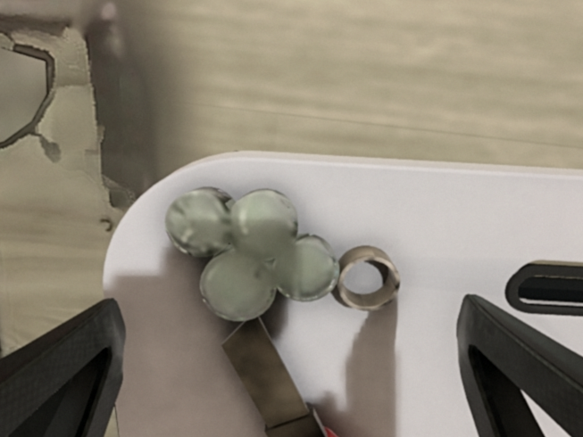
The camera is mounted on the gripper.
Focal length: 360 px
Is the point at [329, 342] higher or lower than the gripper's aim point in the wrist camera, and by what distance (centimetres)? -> 4.6 centimeters down
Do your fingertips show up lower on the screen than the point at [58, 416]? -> no
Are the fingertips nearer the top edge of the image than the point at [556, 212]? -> no
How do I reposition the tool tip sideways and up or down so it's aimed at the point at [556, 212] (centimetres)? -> 9.7 centimeters right / 0.9 centimeters up
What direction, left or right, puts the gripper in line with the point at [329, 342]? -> right
